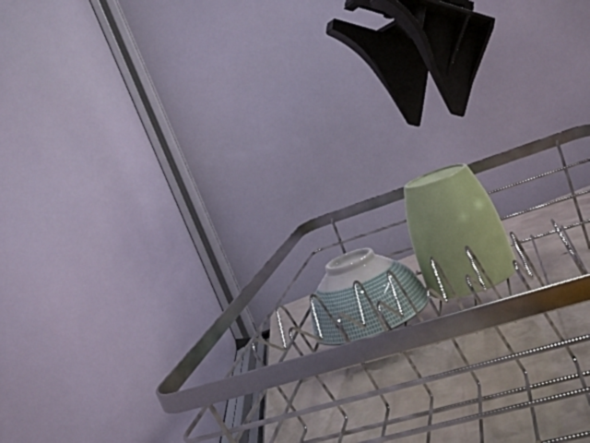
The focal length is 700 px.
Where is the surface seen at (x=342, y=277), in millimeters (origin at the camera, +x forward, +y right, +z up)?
(610, 41, -48)

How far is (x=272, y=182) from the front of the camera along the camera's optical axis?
0.98m

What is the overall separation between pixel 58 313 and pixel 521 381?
31.2 centimetres

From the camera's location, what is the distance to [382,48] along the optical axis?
643mm

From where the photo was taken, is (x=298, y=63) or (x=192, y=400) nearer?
(x=192, y=400)

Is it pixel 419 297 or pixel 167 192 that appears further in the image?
pixel 167 192

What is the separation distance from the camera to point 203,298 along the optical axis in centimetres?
88.6

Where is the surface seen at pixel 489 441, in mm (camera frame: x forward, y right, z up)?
(430, 119, -134)

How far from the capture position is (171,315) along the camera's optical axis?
2.322 ft

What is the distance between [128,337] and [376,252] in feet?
1.69

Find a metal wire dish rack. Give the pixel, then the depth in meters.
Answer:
(305,373), 0.357 meters

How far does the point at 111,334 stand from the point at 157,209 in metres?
0.32

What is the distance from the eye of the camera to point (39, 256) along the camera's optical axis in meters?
0.45

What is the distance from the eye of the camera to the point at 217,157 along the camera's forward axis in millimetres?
978

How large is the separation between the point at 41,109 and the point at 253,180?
1.461 ft

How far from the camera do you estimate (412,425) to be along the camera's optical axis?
48.5 centimetres

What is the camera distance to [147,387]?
21.71 inches

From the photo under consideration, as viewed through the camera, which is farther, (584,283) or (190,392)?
(190,392)
